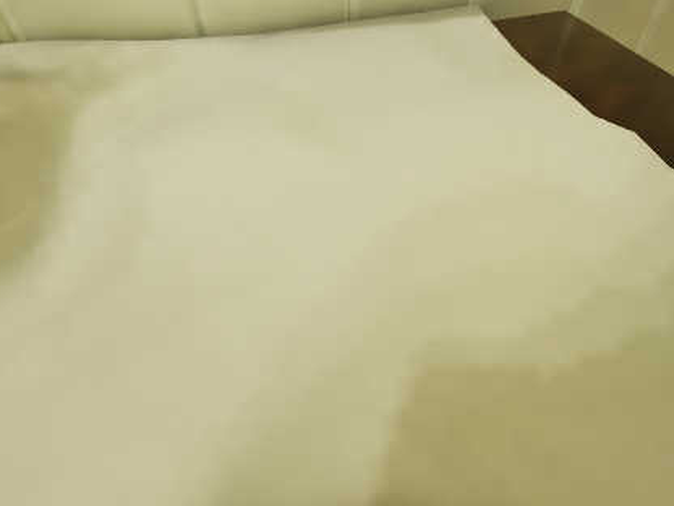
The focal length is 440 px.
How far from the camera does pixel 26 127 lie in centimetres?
19.3

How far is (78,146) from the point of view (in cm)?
18.1

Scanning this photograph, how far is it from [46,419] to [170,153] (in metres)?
0.099

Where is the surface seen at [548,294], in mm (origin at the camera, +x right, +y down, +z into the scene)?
(65, 12, 126)

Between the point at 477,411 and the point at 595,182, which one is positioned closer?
the point at 477,411

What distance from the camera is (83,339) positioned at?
0.125 meters

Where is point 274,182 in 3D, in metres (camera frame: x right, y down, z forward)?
(-0.021, -0.026, 0.162)

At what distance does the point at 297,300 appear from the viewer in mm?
129

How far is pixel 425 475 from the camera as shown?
0.097 meters

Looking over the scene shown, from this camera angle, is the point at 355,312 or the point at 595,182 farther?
the point at 595,182

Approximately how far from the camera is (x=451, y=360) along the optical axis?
4.50 inches

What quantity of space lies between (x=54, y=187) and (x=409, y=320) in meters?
0.135

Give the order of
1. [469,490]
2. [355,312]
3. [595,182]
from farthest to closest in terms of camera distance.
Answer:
[595,182]
[355,312]
[469,490]

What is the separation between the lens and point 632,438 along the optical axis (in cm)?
9.9

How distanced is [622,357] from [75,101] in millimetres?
234

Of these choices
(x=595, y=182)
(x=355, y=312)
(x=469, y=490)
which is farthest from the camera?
(x=595, y=182)

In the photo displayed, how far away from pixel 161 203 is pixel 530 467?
136 mm

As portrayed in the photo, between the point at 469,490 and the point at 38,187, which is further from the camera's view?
the point at 38,187

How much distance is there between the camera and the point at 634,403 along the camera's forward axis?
10.4 centimetres

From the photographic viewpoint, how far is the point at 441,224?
146 mm

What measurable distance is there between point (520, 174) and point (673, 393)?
0.291 feet

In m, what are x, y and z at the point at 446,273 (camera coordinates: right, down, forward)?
(0.035, 0.006, 0.133)

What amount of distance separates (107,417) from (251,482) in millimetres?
39
